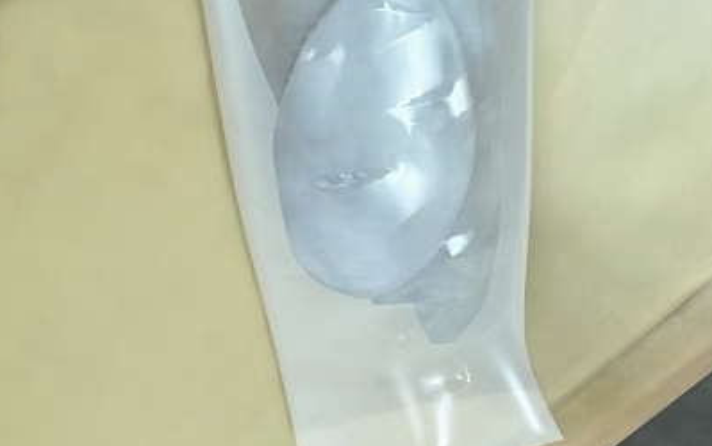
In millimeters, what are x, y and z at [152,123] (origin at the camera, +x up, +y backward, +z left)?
(16, -247, 34)

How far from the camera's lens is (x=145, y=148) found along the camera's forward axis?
0.250 m

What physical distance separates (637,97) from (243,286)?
7.8 centimetres

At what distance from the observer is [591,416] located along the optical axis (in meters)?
0.292

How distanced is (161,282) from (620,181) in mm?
83

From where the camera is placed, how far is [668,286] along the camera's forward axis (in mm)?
272

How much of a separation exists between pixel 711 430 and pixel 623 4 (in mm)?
535

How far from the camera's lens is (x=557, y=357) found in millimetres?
282

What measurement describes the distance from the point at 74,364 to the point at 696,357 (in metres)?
0.119

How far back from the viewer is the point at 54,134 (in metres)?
0.248

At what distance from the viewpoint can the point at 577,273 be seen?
10.61 inches

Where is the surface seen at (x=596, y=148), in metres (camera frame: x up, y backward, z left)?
(0.012, -0.253, -0.041)

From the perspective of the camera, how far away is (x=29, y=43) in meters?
0.237

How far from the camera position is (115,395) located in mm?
285

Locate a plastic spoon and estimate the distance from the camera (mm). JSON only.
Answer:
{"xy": [388, 364], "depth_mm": 257}
